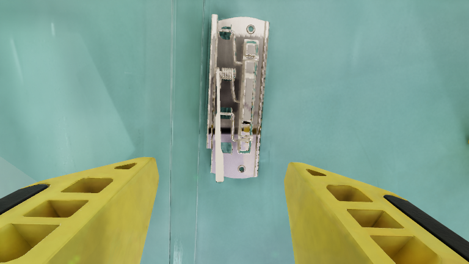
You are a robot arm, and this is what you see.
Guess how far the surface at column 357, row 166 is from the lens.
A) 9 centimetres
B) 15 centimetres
B

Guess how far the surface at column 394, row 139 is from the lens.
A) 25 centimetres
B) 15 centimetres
B

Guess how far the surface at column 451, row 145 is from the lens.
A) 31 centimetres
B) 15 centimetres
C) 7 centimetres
B

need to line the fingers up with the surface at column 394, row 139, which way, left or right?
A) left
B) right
B

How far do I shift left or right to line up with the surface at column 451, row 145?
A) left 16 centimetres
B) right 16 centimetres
B

